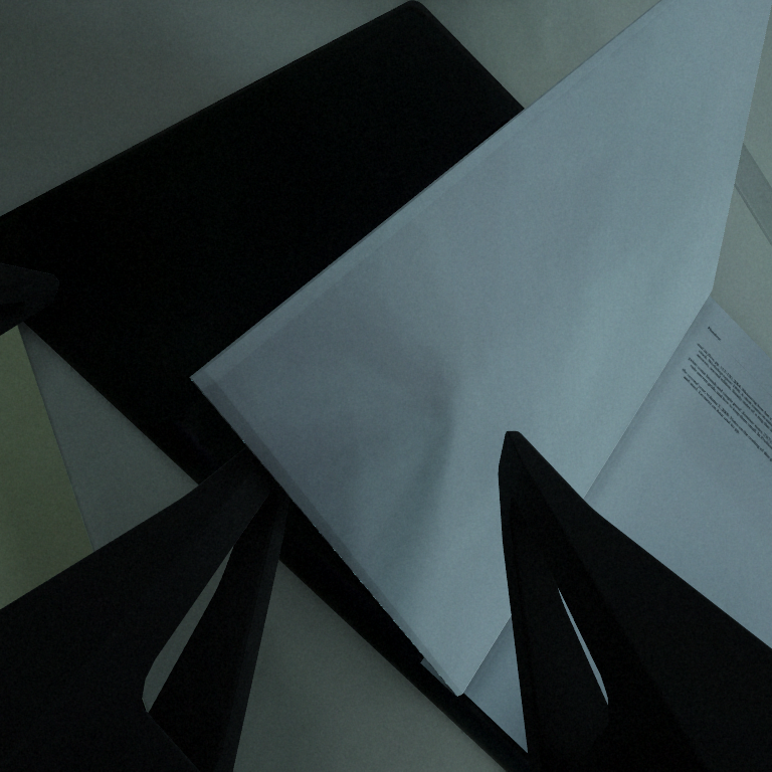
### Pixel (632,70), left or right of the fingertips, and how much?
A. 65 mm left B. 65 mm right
B

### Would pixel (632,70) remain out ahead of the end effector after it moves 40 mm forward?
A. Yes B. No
A

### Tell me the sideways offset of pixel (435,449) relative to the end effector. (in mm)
10 mm right

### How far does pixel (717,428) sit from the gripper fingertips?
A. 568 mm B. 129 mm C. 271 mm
C

